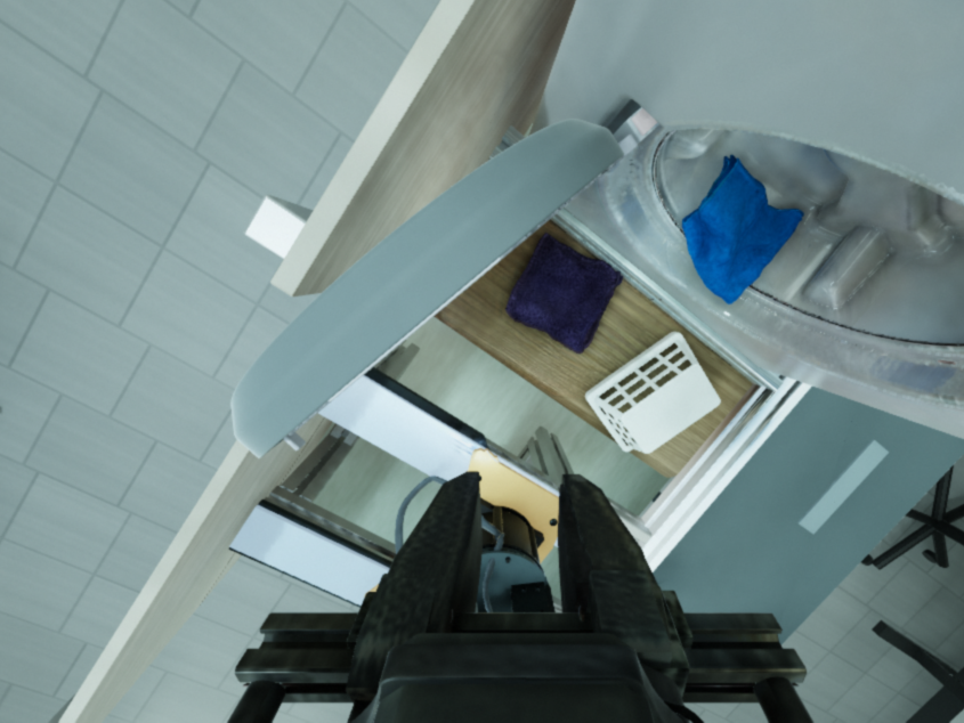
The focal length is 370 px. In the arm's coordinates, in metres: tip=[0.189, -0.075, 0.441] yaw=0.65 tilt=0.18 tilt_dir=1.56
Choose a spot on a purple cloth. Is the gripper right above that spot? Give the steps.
Purple cloth: at (573, 313)
Going straight down, the gripper lands at: (490, 325)
Gap right in the picture ≈ 0.099 m
Gap up in the picture ≈ 0.016 m
Picture right, in the arm's axes = (cos(yaw), sin(yaw)) = (cos(0.65), sin(0.65)) = (0.796, 0.605)
Picture up, in the arm's axes = (-sin(yaw), cos(yaw)) = (-0.605, 0.796)
Move = gap right × picture right + gap up × picture up = 0.099 × (0.796, 0.605) + 0.016 × (-0.605, 0.796) = (0.069, 0.073) m
New position = tip + move = (0.189, -0.075) + (0.069, 0.073) = (0.258, -0.002) m
Distance to move = √(0.069² + 0.073²) = 0.100 m
Lined up (within 0.02 m)? 0.100 ≥ 0.02, so no
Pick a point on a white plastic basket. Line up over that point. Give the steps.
White plastic basket: at (682, 392)
Going straight down, the gripper lands at: (490, 325)
Gap right in the picture ≈ 0.217 m
Gap up in the picture ≈ -0.070 m
Picture right, in the arm's axes = (cos(yaw), sin(yaw)) = (cos(0.65), sin(0.65)) = (0.796, 0.605)
Picture up, in the arm's axes = (-sin(yaw), cos(yaw)) = (-0.605, 0.796)
Move = gap right × picture right + gap up × picture up = 0.217 × (0.796, 0.605) + (-0.070) × (-0.605, 0.796) = (0.215, 0.076) m
New position = tip + move = (0.189, -0.075) + (0.215, 0.076) = (0.404, 0.001) m
Distance to move = √(0.215² + 0.076²) = 0.228 m
Lined up already (within 0.02 m)? 0.228 ≥ 0.02, so no
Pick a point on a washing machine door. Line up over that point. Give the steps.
Washing machine door: at (390, 294)
Going straight down, the gripper lands at: (490, 325)
Gap right in the picture ≈ -0.035 m
Gap up in the picture ≈ 0.059 m
Picture right, in the arm's axes = (cos(yaw), sin(yaw)) = (cos(0.65), sin(0.65)) = (0.796, 0.605)
Picture up, in the arm's axes = (-sin(yaw), cos(yaw)) = (-0.605, 0.796)
Move = gap right × picture right + gap up × picture up = -0.035 × (0.796, 0.605) + 0.059 × (-0.605, 0.796) = (-0.064, 0.026) m
New position = tip + move = (0.189, -0.075) + (-0.064, 0.026) = (0.125, -0.049) m
Distance to move = √((-0.064)² + 0.026²) = 0.069 m
Lined up already (within 0.02 m)? 0.069 ≥ 0.02, so no
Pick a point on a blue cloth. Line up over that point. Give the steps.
Blue cloth: at (728, 222)
Going straight down, the gripper lands at: (490, 325)
Gap right in the picture ≈ 0.197 m
Gap up in the picture ≈ 0.105 m
Picture right, in the arm's axes = (cos(yaw), sin(yaw)) = (cos(0.65), sin(0.65)) = (0.796, 0.605)
Picture up, in the arm's axes = (-sin(yaw), cos(yaw)) = (-0.605, 0.796)
Move = gap right × picture right + gap up × picture up = 0.197 × (0.796, 0.605) + 0.105 × (-0.605, 0.796) = (0.093, 0.203) m
New position = tip + move = (0.189, -0.075) + (0.093, 0.203) = (0.282, 0.128) m
Distance to move = √(0.093² + 0.203²) = 0.223 m
Lined up already (within 0.02 m)? 0.223 ≥ 0.02, so no
